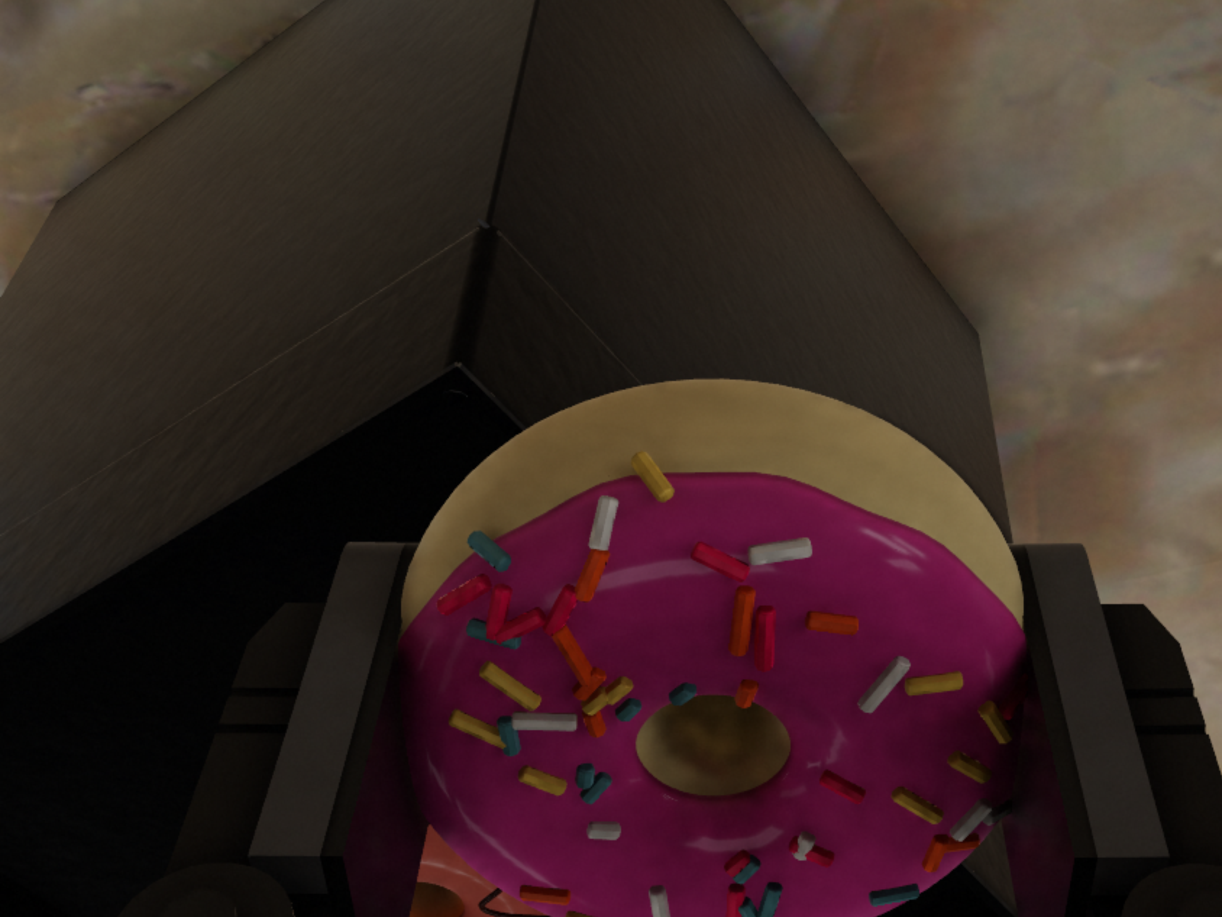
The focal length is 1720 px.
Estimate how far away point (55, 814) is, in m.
0.27
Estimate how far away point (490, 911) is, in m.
0.25
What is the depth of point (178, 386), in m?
0.24
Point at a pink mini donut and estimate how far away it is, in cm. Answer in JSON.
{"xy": [823, 713], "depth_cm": 13.5}
